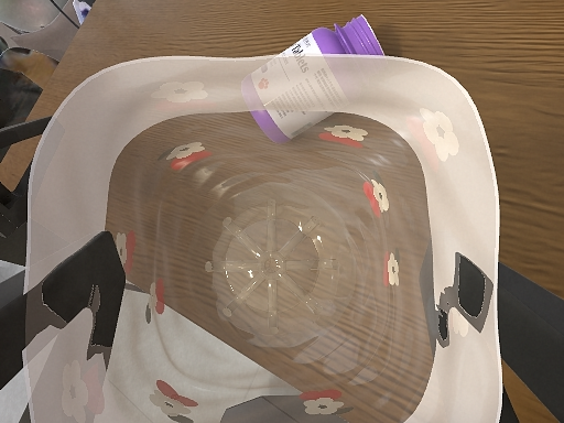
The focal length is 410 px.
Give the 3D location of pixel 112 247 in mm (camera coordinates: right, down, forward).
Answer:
(-34, 7, 80)

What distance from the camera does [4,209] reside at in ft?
0.898

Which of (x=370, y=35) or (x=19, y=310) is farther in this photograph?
(x=370, y=35)

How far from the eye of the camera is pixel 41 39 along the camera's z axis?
1608 mm

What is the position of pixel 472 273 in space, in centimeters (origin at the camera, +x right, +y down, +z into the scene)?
(2.9, 1.0, 6.3)

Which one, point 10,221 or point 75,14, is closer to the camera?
point 10,221

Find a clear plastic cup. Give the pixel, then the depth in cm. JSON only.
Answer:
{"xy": [349, 191], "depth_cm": 12.3}

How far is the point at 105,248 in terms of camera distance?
0.253 ft

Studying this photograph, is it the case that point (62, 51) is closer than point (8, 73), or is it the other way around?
point (8, 73)

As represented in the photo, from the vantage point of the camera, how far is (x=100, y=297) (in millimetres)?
75

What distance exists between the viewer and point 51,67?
1.554 meters

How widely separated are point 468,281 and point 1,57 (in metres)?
1.776

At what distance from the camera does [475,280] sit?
0.062m

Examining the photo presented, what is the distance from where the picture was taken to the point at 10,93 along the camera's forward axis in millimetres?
1101

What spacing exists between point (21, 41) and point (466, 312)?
76.23 inches

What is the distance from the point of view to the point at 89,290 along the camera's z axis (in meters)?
0.071

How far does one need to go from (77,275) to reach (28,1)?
196.1cm

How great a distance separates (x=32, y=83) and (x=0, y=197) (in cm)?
104.5
